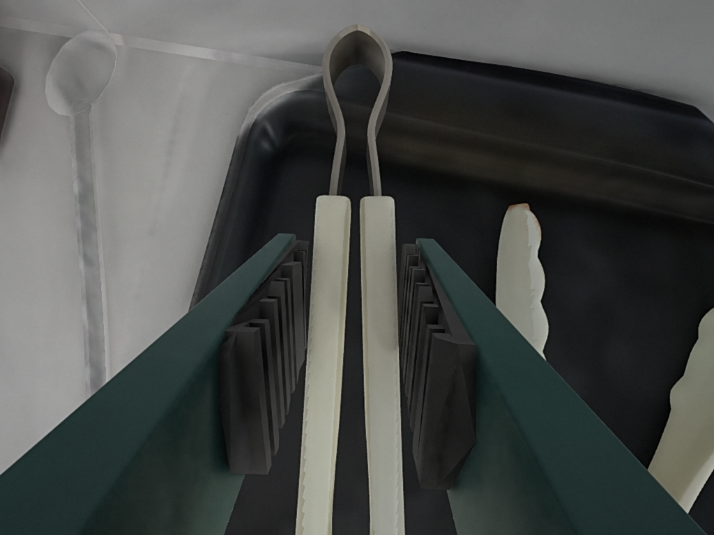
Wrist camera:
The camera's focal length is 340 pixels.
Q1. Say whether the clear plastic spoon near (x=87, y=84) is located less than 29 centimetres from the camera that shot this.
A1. Yes.

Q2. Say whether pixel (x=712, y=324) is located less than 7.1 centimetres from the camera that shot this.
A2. No.

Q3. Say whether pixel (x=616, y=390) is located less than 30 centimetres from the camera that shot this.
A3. Yes.

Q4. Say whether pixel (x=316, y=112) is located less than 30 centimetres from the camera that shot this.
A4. Yes.

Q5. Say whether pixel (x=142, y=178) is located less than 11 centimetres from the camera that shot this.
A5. No.

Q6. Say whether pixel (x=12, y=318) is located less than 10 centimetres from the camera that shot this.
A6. No.

